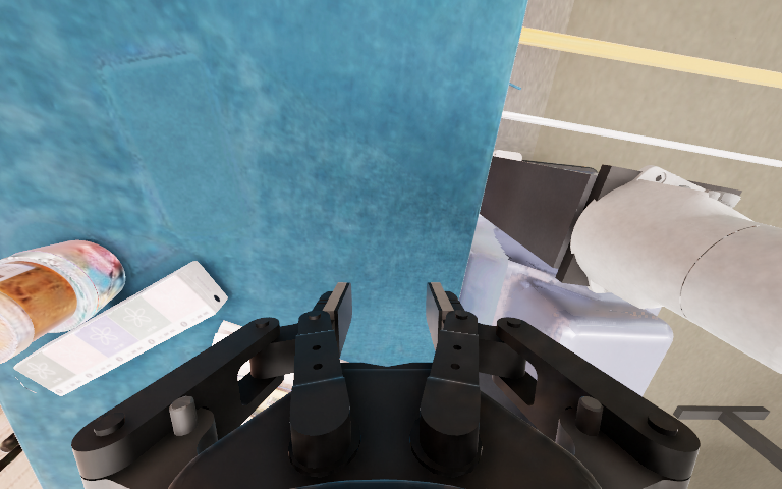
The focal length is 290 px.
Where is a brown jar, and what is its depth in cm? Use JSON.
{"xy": [34, 294], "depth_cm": 28.2}
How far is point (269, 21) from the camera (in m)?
0.300
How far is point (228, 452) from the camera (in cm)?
5.9
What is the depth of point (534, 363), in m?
0.091
